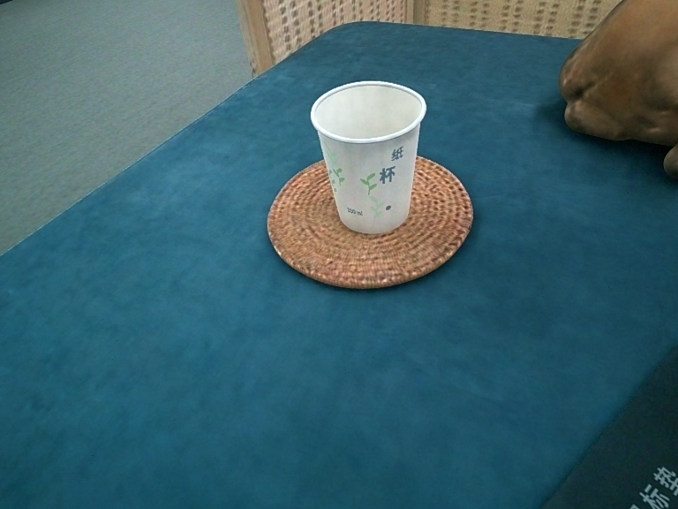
Measure the point at <598, 291> to the white paper cup seen at <374, 190>, straight line. (Unit: centimetres) Format: JSON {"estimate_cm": 15.1}
Quick one: depth of the brown rattan coaster seen at <401, 254>? (Unit: centimetres) Format: JSON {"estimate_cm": 28.5}
Quick sanity check: the white paper cup seen at <374, 190> more than 40 centimetres out from the camera? Format: JSON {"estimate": false}
